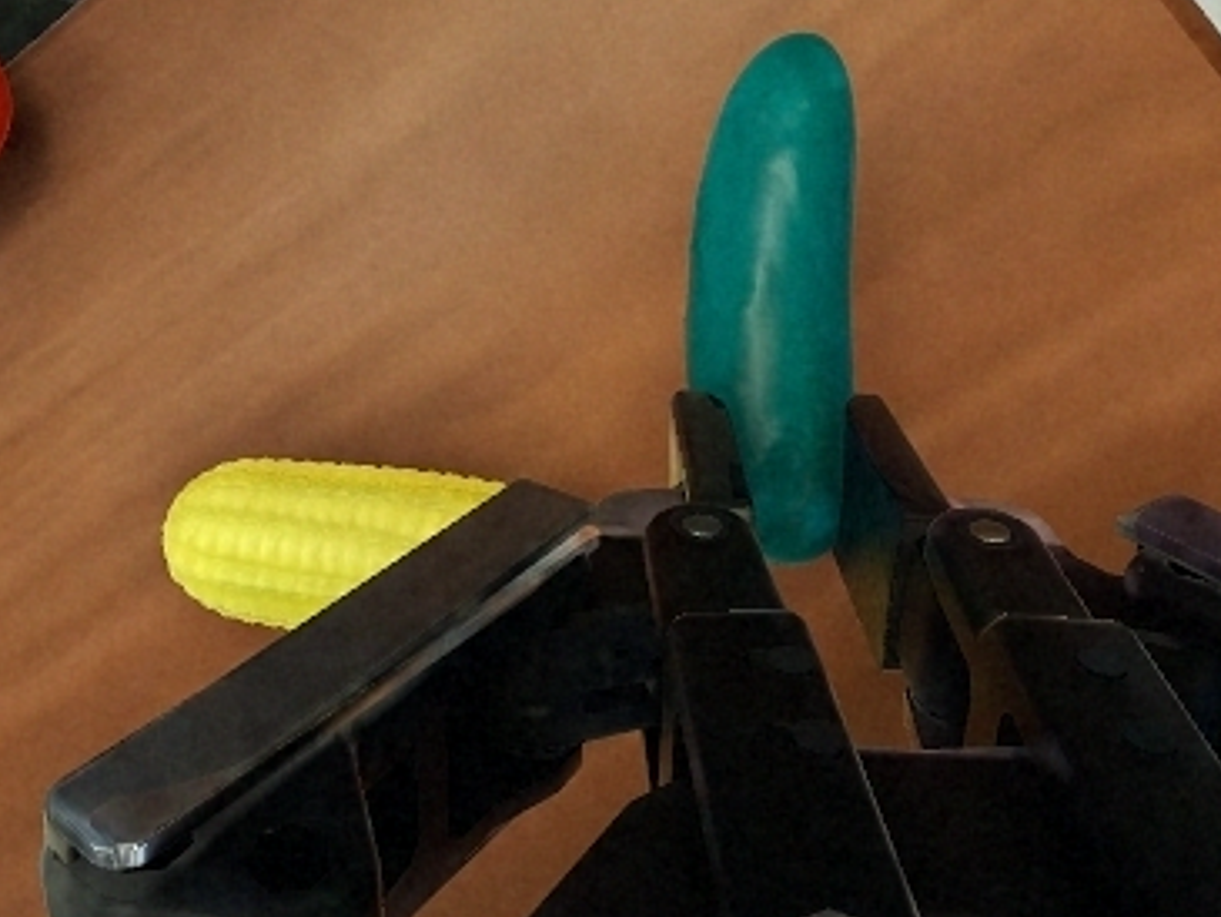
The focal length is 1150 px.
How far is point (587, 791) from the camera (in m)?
0.229
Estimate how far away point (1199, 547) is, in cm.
11.3
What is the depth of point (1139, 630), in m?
0.116
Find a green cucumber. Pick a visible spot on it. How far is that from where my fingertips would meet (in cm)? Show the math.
Where the fingertips would meet: at (773, 453), depth ≈ 16.9 cm
Green cucumber: at (767, 256), depth ≈ 15.9 cm
Ahead = object depth - fingertip depth = 15.9 - 16.9 = -1.0 cm
Right of the fingertips ≈ -0.3 cm
Down from the fingertips ≈ -2.8 cm
Total distance = √(ahead² + right² + down²) = √((-1.0)² + (-0.3)² + (-2.8)²) = 3.0 cm
